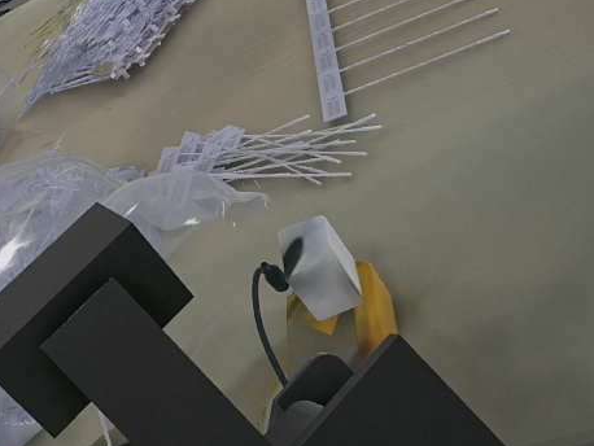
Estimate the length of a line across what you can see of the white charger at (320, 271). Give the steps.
Physical size ≈ 5.7 cm
Edges: (300, 221), (337, 313)
Size in pixels = √((337 - 300)² + (313 - 221)²) = 99 px
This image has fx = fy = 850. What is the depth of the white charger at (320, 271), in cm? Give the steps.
Distance = focal length · physical size / size in pixels = 850 · 5.7 / 99 = 48.9 cm
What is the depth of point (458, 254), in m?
0.54
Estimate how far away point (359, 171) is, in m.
0.66
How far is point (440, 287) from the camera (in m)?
0.53
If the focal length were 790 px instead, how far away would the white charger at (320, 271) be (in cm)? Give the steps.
Distance = focal length · physical size / size in pixels = 790 · 5.7 / 99 = 45.5 cm
